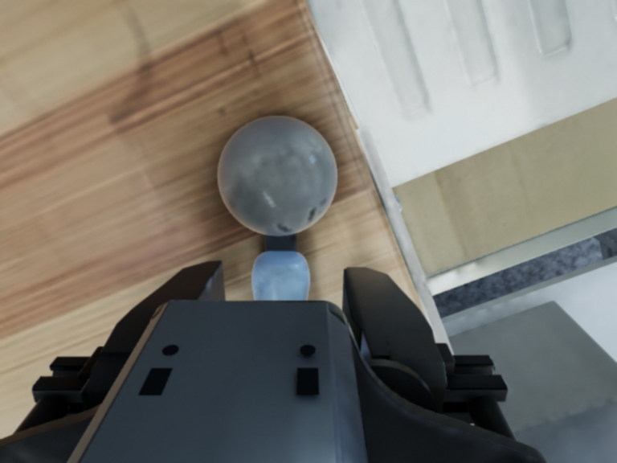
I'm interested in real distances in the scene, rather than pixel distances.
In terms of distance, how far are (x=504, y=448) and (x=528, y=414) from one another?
1.368ft

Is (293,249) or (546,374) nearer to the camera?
(293,249)

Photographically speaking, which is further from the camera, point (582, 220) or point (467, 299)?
point (467, 299)

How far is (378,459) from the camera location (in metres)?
0.073

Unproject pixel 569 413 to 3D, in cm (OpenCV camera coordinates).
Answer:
(24.5, 17.1, 40.7)

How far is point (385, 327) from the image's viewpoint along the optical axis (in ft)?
0.312

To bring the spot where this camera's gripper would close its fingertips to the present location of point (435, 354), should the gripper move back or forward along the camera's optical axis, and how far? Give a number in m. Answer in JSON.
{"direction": "back", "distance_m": 0.048}

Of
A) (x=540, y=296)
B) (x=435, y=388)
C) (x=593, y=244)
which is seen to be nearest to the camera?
(x=435, y=388)

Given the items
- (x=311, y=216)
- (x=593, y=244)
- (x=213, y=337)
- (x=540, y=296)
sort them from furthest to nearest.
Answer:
(x=593, y=244) → (x=540, y=296) → (x=311, y=216) → (x=213, y=337)

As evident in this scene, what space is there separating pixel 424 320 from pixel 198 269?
64mm

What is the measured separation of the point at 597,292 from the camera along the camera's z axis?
1.767ft

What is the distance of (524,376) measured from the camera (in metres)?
0.460

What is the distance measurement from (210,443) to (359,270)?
0.092 m

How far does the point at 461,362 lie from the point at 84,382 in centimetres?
8.1

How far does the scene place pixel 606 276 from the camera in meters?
0.530

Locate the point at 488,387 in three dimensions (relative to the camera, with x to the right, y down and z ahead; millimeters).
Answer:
(37, 32, 90)

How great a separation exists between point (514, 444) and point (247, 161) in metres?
0.087

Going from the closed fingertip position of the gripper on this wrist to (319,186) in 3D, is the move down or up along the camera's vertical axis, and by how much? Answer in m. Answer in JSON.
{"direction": "up", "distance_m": 0.033}

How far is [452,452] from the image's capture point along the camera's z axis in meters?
0.072

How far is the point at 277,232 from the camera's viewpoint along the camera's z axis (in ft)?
0.418

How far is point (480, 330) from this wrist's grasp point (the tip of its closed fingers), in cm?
48.0

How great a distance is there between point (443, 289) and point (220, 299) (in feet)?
0.486

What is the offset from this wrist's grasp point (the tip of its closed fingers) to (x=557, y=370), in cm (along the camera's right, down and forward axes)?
(26.7, 12.4, 31.6)

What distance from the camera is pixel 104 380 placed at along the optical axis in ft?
0.273

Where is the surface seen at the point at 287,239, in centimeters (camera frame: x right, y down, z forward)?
(-0.7, 0.2, 13.7)

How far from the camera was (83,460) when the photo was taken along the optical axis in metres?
0.038

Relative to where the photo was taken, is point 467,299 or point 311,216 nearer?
point 311,216
